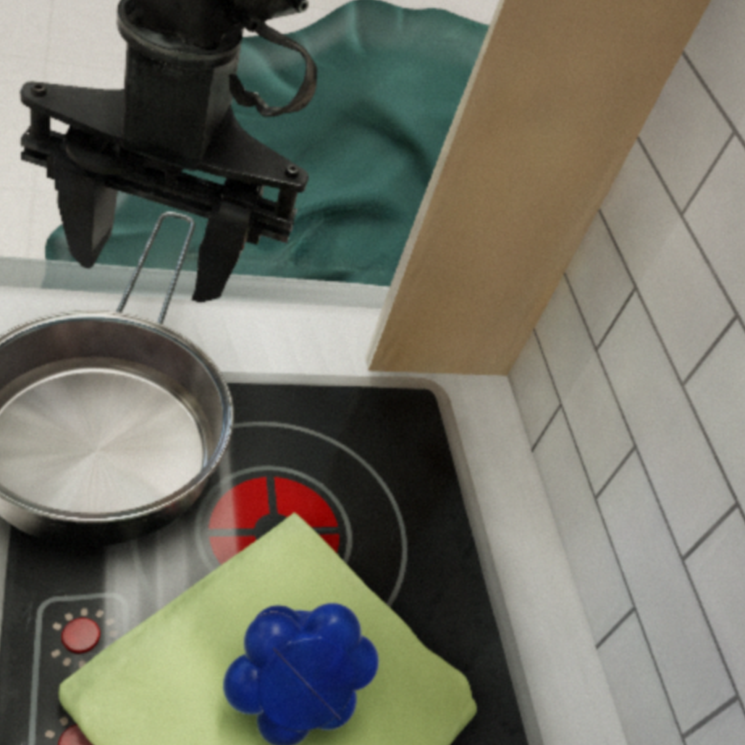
[request] How wide must the gripper open to fit around the blue bumpy ball @ (320, 665)?
[reply] Approx. 4.3 centimeters
[request] Can you measure the blue bumpy ball @ (320, 665) to the silver pot @ (115, 461)?
[reply] Approx. 12.7 centimeters
[request] The silver pot @ (115, 461) or the blue bumpy ball @ (320, 665), which one's closer?
[reply] The blue bumpy ball
